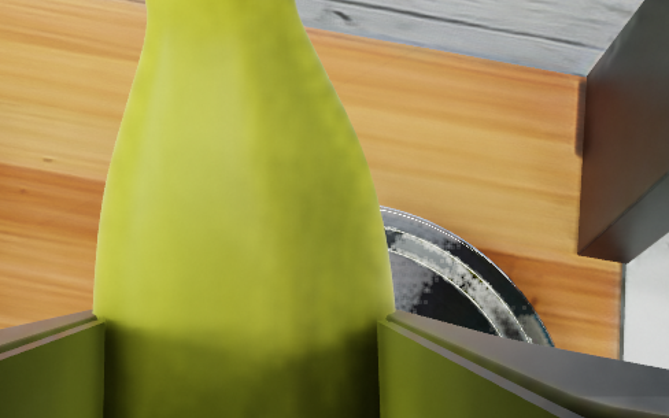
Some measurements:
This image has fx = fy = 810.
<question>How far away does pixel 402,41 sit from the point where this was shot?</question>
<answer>Around 20.6 centimeters</answer>
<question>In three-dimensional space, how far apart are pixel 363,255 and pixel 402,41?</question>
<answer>Around 13.9 centimeters</answer>
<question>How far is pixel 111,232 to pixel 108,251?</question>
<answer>Around 0.2 centimeters</answer>
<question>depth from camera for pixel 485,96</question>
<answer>Around 20.4 centimeters</answer>
